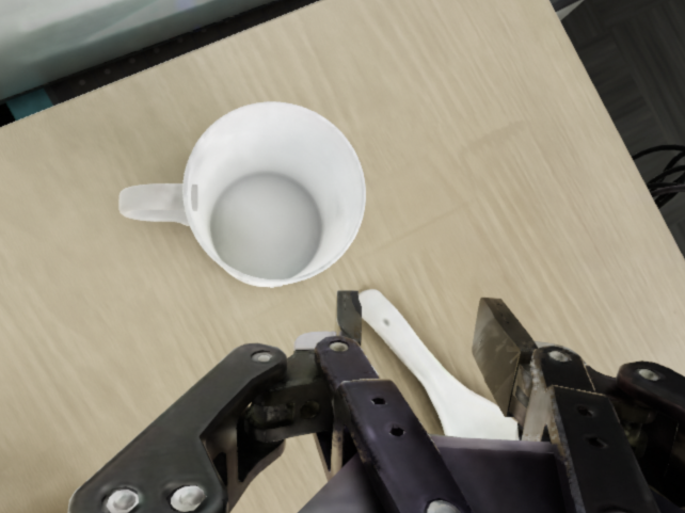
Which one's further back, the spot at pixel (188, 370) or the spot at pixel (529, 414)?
spot at pixel (188, 370)
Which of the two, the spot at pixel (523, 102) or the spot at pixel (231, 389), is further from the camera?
spot at pixel (523, 102)
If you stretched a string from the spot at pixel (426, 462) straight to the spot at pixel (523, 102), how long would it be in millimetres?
296
